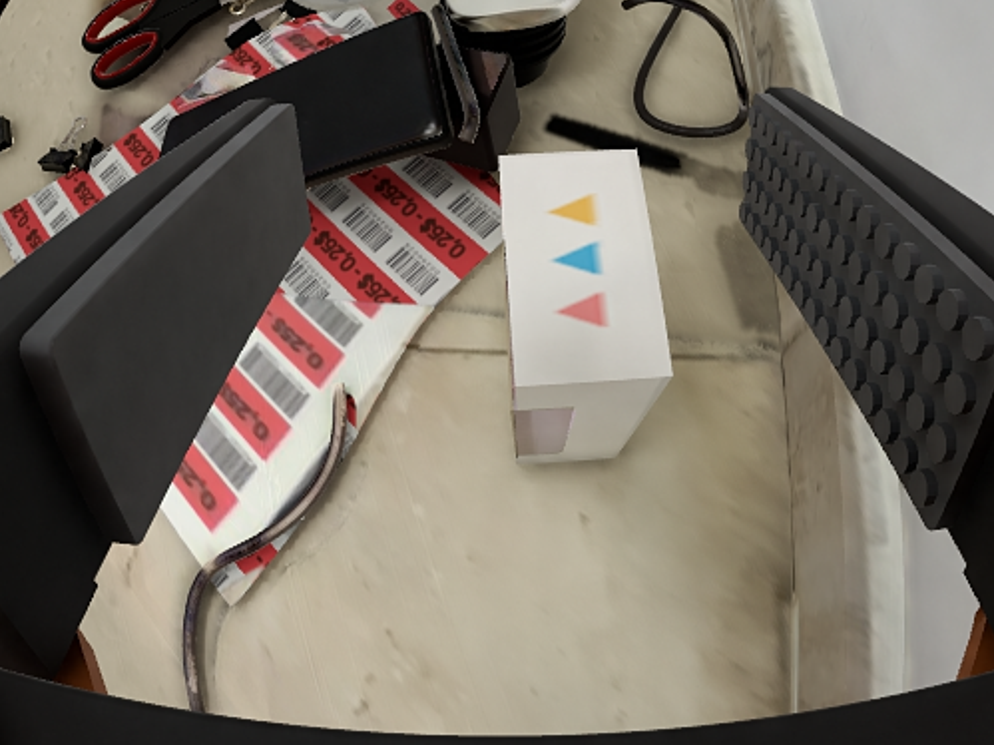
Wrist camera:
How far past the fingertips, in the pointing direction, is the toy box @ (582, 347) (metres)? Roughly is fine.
0.07 m

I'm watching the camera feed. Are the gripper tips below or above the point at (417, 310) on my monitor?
Above

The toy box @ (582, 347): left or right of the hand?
Right

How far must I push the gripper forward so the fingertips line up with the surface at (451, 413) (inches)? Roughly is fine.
7 in

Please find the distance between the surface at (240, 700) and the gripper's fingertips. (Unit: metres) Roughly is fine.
0.31 m

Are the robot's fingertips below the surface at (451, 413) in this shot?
No

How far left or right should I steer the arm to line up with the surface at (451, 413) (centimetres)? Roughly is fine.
3 cm left

